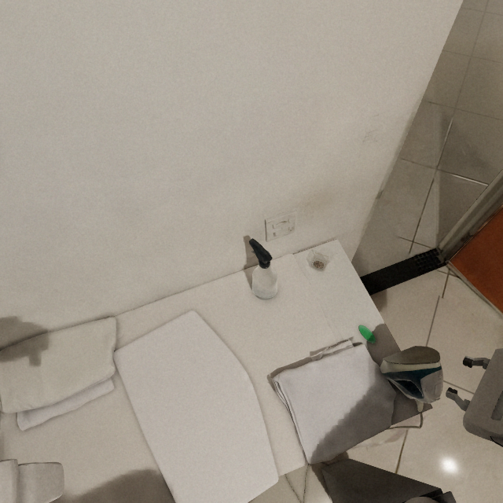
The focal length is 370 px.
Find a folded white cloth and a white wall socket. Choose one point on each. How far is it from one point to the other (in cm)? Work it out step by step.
Folded white cloth: pixel (359, 403), depth ~ 95.6 cm
White wall socket: pixel (284, 225), depth ~ 100.8 cm
Difference in the image plane ~ 49.8 cm
Depth difference = 100.8 - 95.6 = 5.2 cm
Total distance = sqrt(difference in the image plane**2 + depth difference**2) = sqrt(49.8**2 + 5.2**2) = 50.1 cm
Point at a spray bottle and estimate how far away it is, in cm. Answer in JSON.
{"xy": [266, 279], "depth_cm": 102.1}
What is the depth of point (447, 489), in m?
1.642
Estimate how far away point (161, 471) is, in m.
0.928
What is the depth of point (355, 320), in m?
1.085
